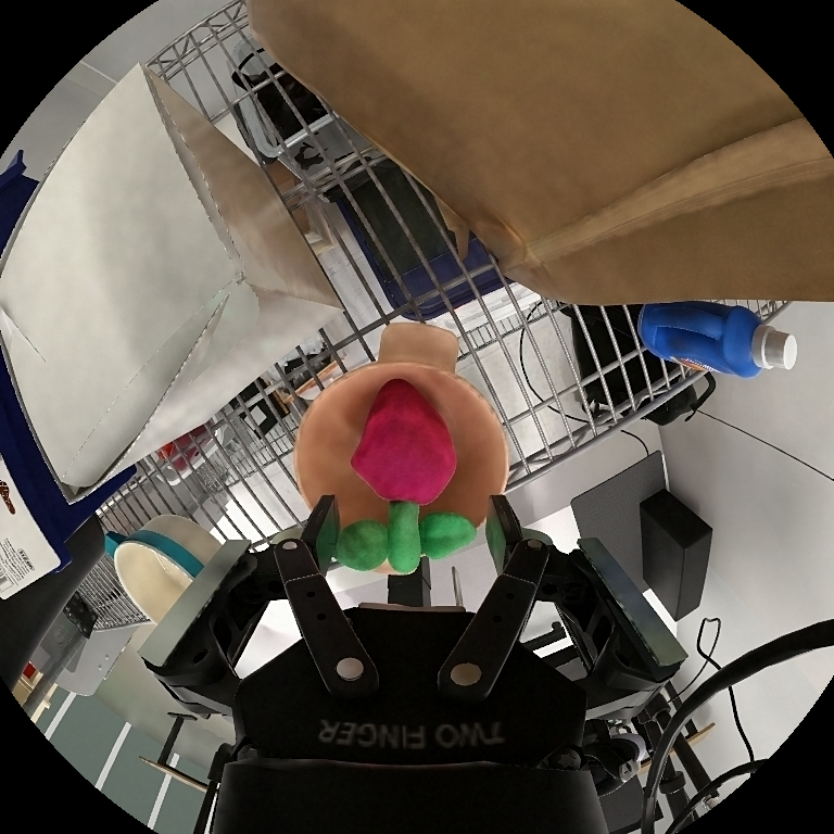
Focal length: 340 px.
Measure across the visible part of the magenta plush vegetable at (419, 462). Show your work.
True size ~ 10.1 cm
Opposite edges: (399, 572), (431, 404)
Size in pixels = sqrt((431 - 399)**2 + (572 - 404)**2) = 171 px
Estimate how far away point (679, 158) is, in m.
0.049
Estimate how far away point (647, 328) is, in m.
0.192
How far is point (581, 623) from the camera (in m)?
0.091
